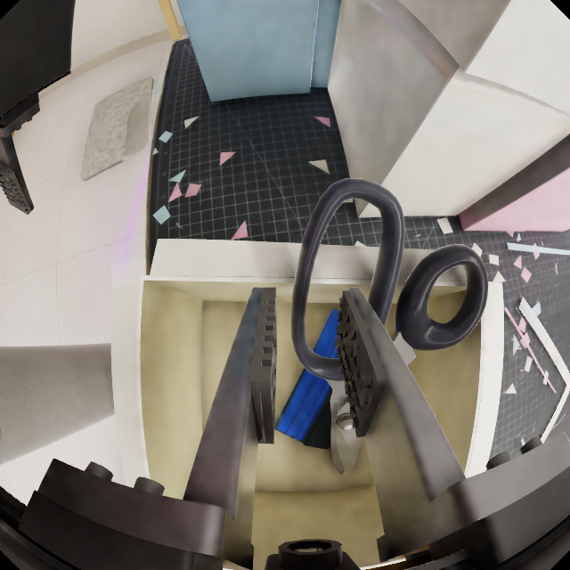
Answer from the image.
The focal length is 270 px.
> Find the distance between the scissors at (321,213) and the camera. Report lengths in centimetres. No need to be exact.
8
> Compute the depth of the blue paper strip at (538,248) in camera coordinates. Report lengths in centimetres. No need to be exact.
21
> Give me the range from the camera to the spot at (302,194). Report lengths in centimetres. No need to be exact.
22
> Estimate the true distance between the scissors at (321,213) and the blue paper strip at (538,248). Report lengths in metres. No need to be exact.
0.31
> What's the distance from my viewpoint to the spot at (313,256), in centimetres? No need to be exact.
9
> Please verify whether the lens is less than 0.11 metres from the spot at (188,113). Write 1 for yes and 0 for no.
0
